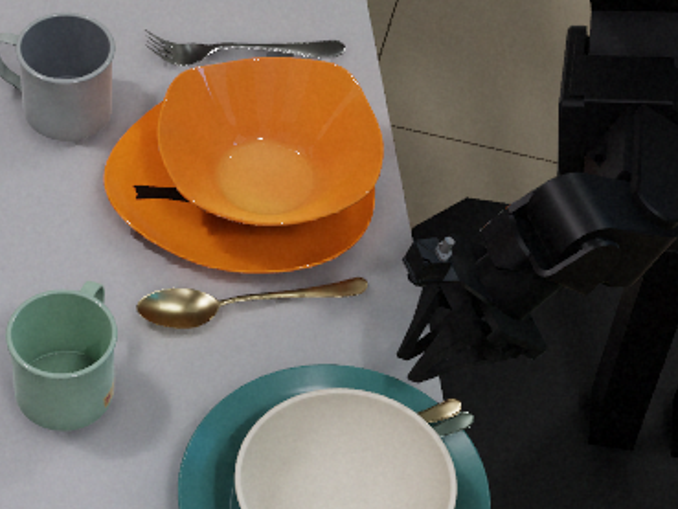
- Estimate how far from the lens the silver fork @ (201, 52) is.
- About 6.2 ft
- Could you estimate how far the golden spoon @ (186, 307) is from the camera?
- About 5.5 ft
- Check whether the green mug @ (74, 383) lies at a greater depth than the orange bowl @ (293, 149).
- No
- What depth would a depth sensor at the camera report for the grey cup @ (56, 54)?
- About 6.0 ft
- Let me know the depth of the white dish @ (344, 487).
- About 5.1 ft
- Estimate how far the surface at (623, 24) lies from the golden spoon @ (186, 307) in the physical scene.
- About 1.5 ft
- I need to know which of the surface at (623, 24) and the surface at (522, 475) is farther from the camera.
- The surface at (522, 475)
